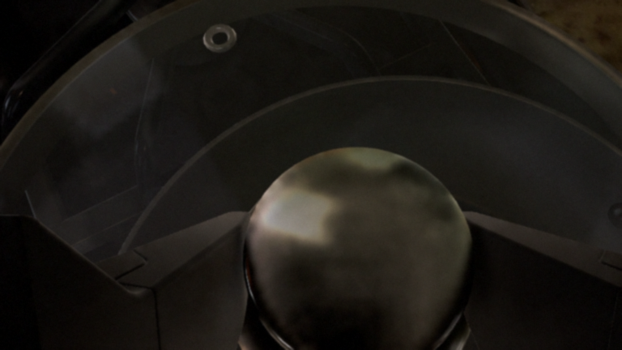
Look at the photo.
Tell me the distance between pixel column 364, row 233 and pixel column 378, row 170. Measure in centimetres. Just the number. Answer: 1.2
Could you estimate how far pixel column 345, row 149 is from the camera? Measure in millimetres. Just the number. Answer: 98
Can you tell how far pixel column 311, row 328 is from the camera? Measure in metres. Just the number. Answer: 0.086
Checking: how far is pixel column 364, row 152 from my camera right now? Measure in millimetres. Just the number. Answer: 98
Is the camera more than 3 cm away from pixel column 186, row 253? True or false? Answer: True.
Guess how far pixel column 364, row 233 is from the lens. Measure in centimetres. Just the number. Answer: 9.2
